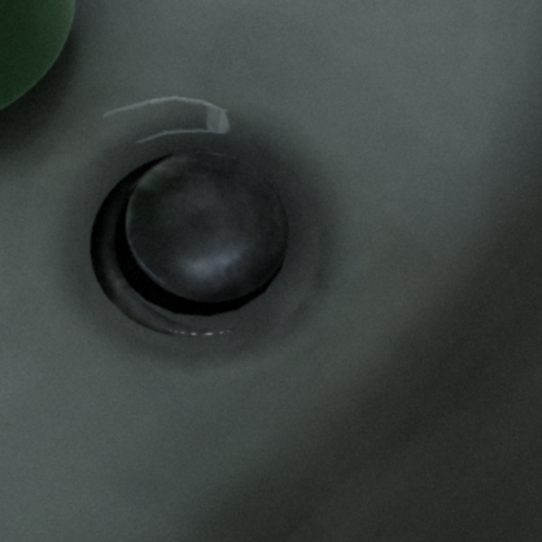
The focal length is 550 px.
Operator: Can I get the width of the basin drain stopper at 193,234 in centimeters?
Robot: 3.5
Operator: What depth would a depth sensor at the camera report for the basin drain stopper at 193,234 in centimeters?
Robot: 11.6
